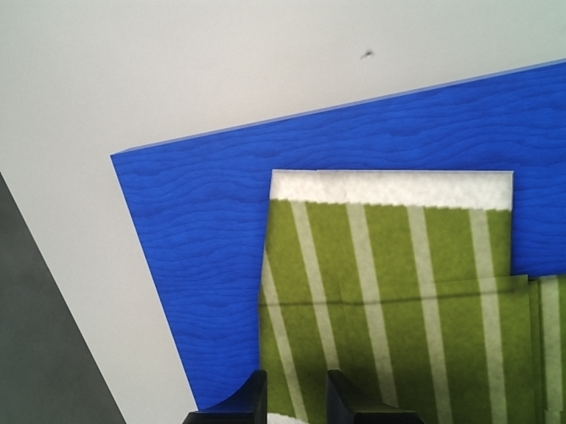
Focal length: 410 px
**Question:** Relative to the camera, is the spot at (180,110) nearer than the spot at (553,382)?
1) Yes
2) No
**Answer:** 2) No

**Question:** In this picture, how far from the camera is the spot at (114,160)?
1) 0.076m
2) 0.357m
3) 0.213m
4) 0.127m
**Answer:** 3) 0.213m

**Question:** Which one is less deep in the scene, the spot at (328,324) or the spot at (467,101)?
1) the spot at (467,101)
2) the spot at (328,324)
**Answer:** 1) the spot at (467,101)

